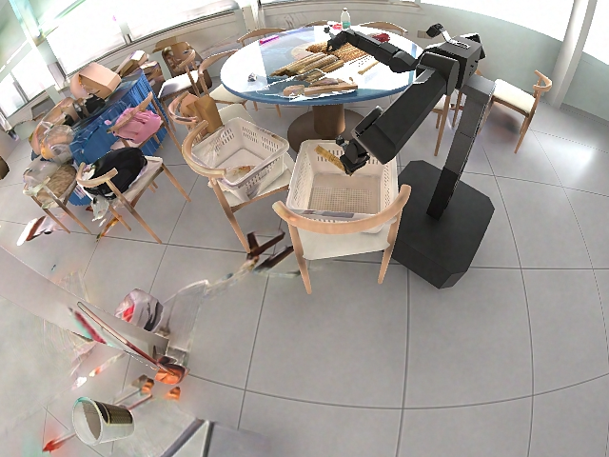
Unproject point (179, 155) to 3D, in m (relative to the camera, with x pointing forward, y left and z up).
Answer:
(2.317, 1.175, 0.684)

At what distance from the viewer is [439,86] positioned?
0.600 m

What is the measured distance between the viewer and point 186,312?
1.480 meters

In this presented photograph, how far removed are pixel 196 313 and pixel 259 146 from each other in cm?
102.6

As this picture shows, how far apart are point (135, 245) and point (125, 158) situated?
0.700 meters

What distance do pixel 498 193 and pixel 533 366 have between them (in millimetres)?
1237

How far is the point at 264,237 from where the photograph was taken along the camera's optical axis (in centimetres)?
170.7

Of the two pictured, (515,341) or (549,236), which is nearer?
(515,341)

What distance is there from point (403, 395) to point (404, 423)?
0.147m

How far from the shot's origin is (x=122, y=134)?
5.292 feet

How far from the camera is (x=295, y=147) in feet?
6.884

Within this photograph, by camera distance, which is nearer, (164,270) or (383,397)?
(383,397)

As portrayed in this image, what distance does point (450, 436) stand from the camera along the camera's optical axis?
93.7 cm

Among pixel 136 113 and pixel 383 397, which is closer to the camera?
pixel 383 397

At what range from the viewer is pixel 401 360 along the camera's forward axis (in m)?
1.208

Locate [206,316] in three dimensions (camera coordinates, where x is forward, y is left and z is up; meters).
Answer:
(1.457, 0.571, -0.511)

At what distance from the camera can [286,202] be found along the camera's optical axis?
1045 mm

